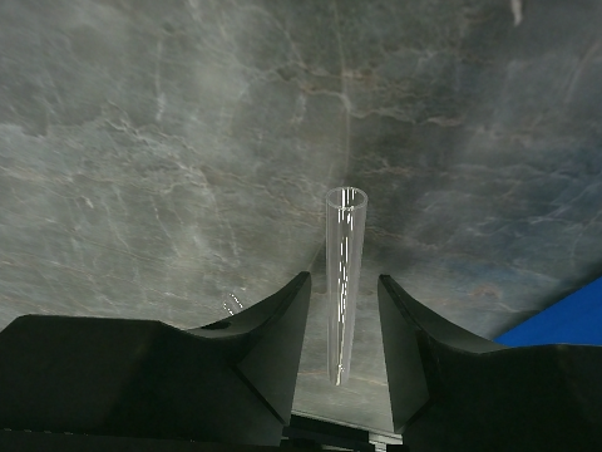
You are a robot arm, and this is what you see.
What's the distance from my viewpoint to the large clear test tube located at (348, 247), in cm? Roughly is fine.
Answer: 12 centimeters
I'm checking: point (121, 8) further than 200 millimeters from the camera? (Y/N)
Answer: N
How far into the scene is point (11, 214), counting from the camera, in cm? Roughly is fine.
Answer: 17 centimeters
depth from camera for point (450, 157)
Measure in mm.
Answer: 100 millimeters
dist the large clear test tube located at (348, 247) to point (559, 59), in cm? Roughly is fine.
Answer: 10 centimeters
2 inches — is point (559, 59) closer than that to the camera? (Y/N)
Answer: N
